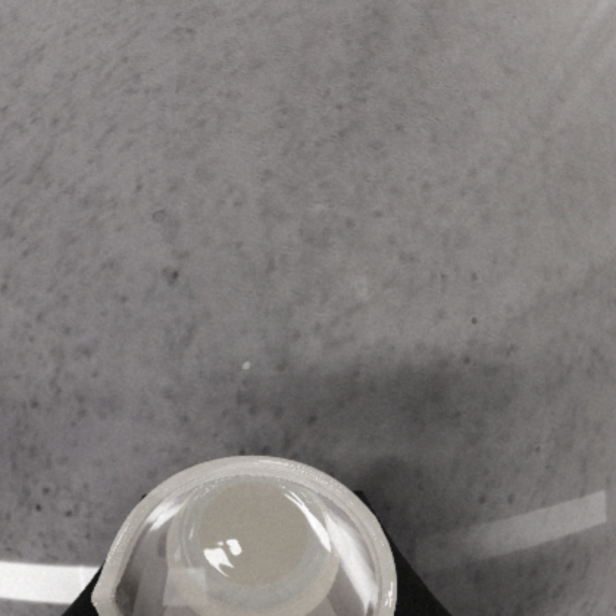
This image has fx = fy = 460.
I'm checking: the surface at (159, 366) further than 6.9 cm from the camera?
yes
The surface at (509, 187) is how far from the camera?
approximately 17.3 cm
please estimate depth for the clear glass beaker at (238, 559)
approximately 9.9 cm
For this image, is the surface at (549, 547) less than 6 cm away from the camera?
no
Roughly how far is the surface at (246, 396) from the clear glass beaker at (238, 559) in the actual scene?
approximately 5.1 cm
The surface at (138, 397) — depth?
approximately 13.3 cm
